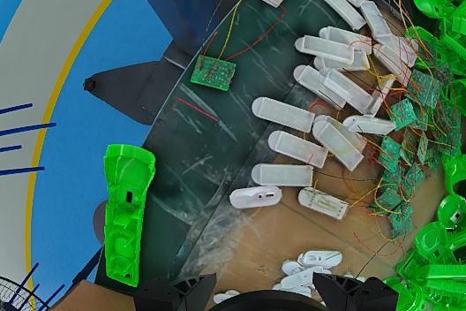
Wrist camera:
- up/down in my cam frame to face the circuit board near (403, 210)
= up
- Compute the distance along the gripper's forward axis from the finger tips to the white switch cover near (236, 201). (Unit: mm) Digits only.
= 24
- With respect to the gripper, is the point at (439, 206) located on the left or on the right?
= right
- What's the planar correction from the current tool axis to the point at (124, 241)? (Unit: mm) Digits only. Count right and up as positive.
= (-154, 16)
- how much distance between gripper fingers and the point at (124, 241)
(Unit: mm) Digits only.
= 156
